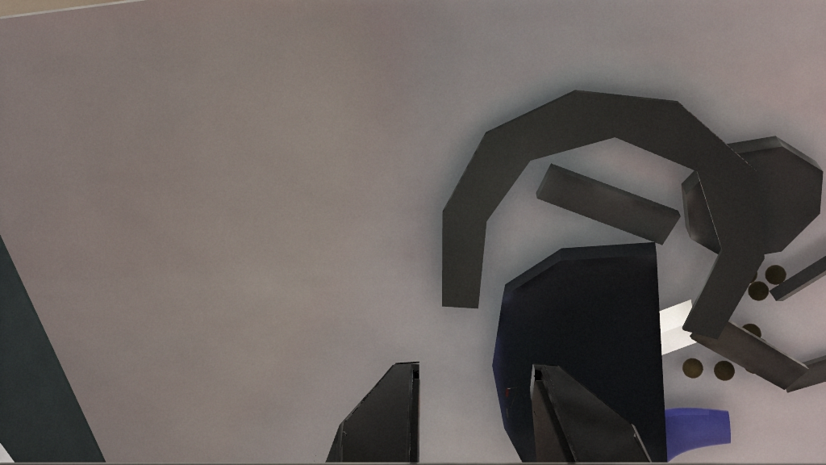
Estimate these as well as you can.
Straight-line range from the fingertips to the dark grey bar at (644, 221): 43 millimeters.
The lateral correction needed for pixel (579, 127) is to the right.
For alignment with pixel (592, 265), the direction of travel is right.
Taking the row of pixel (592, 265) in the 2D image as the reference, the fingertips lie below it.
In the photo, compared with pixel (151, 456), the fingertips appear higher.
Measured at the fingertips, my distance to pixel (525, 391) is 40 millimeters.
